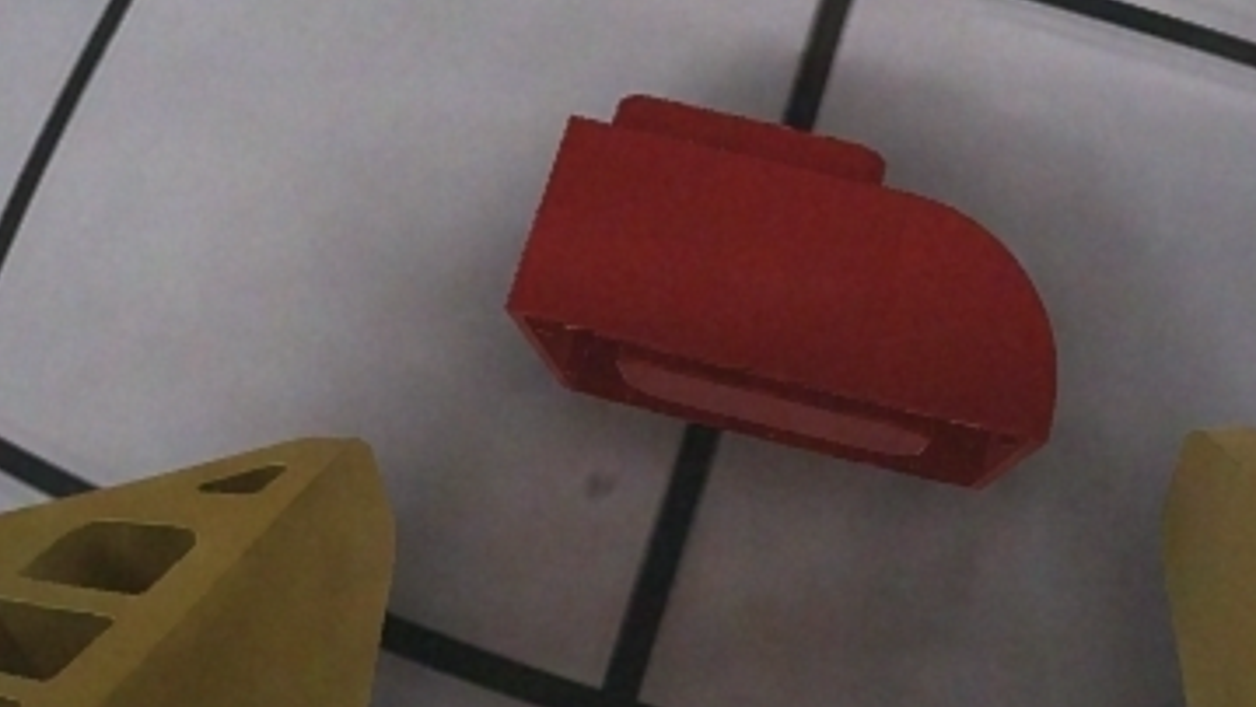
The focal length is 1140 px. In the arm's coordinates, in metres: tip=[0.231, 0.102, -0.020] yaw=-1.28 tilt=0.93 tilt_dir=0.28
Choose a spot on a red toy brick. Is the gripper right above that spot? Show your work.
Red toy brick: at (879, 355)
Going straight down, the gripper lands at: (767, 519)
Offset right in the picture ≈ 0.009 m
Offset up in the picture ≈ 0.011 m
Picture right, in the arm's axes = (cos(yaw), sin(yaw)) = (cos(-1.28), sin(-1.28)) = (0.287, -0.958)
Picture up, in the arm's axes = (-sin(yaw), cos(yaw)) = (0.958, 0.287)
Move = offset right × picture right + offset up × picture up = 0.009 × (0.287, -0.958) + 0.011 × (0.958, 0.287) = (0.013, -0.005) m
New position = tip + move = (0.231, 0.102) + (0.013, -0.005) = (0.244, 0.097) m
Length of the move = √(0.013² + (-0.005)²) = 0.014 m
Lined up (within 0.02 m)? 0.014 < 0.02, so yes
